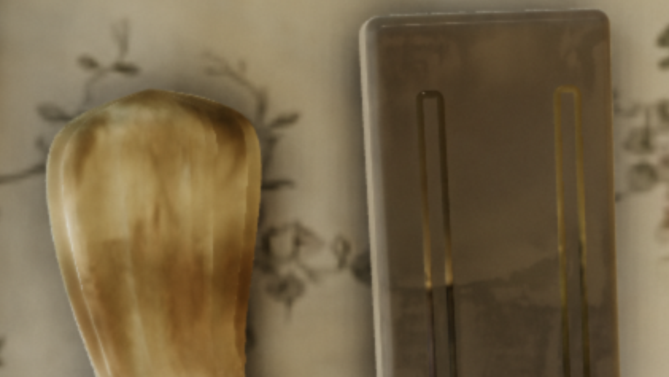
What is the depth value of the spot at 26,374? Estimated at 10 inches.
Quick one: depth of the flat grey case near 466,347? The flat grey case near 466,347 sits about 10 inches away.
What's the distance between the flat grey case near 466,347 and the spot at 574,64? Just about 2 inches.
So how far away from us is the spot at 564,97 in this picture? It's roughly 10 inches from the lens.
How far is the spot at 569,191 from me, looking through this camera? It's roughly 10 inches from the lens.
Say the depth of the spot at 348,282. Estimated at 10 inches.
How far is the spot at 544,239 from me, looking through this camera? It's about 10 inches away.
